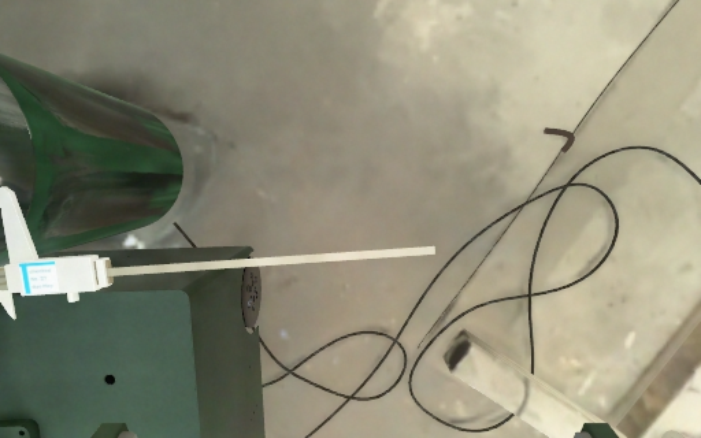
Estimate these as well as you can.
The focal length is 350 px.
Camera-wise, the surface at [166, 212] or the surface at [111, 372], which is closer?
=> The surface at [111, 372]
Let me know the depth of the surface at [33, 268]. Answer in millimeters.
=> 308 mm
Looking at this photo, would you say the surface at [551, 166] is nearer to the camera than the surface at [163, 329]? Yes or no?
=> No
Judging by depth only, is the surface at [234, 389] nearer to the viewer than the surface at [156, 319]? Yes or no?
=> No
